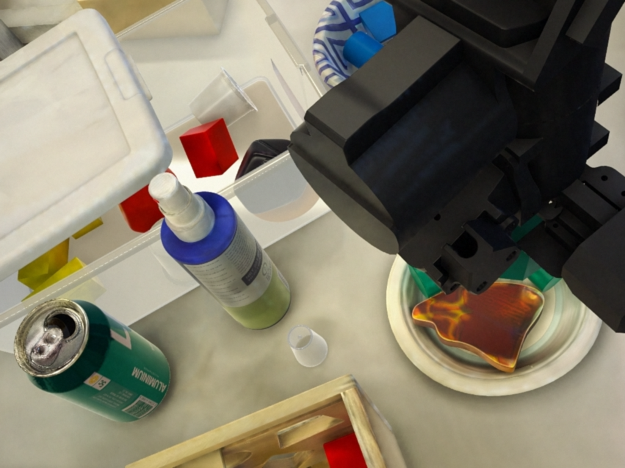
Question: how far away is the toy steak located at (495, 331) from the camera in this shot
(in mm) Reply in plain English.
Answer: It's about 499 millimeters away.

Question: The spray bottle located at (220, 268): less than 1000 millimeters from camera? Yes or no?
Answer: yes

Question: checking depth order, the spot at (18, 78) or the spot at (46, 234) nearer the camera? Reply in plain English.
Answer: Going with the spot at (46, 234).

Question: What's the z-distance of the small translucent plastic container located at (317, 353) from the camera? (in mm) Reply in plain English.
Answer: That's 528 millimeters.

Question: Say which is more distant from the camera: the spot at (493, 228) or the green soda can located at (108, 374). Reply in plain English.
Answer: The green soda can located at (108, 374), by depth.

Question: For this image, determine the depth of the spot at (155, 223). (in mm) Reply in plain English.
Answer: Looks like 576 millimeters.

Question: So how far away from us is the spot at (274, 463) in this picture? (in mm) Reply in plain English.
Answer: The depth is 482 millimeters.

